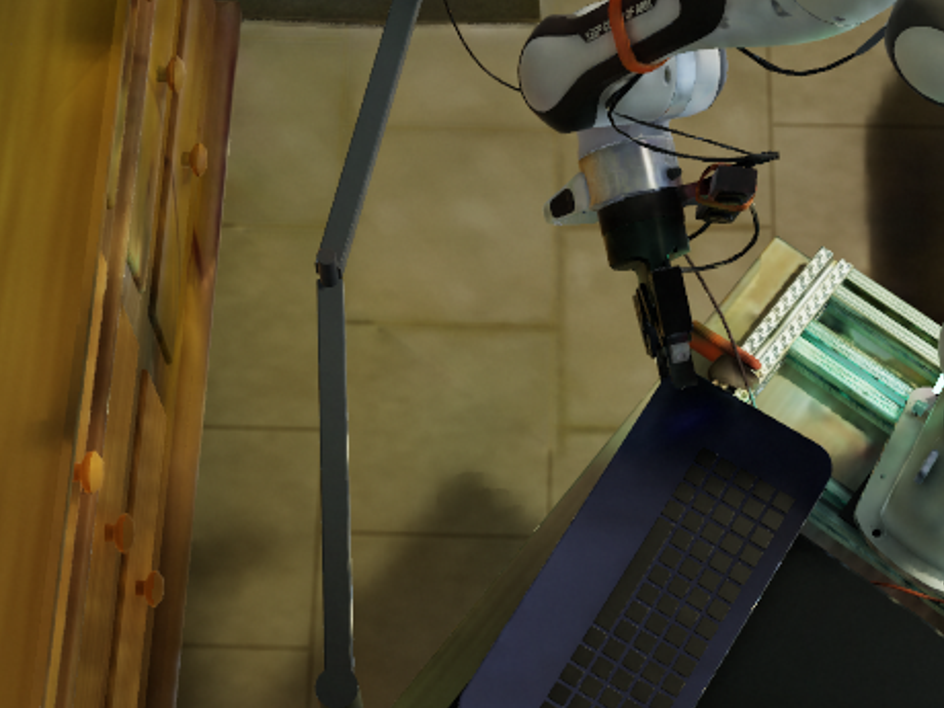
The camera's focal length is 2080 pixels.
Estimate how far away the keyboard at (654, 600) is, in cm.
175.8
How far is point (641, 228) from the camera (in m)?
1.838
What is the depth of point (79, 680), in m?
2.166
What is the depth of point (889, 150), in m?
2.965
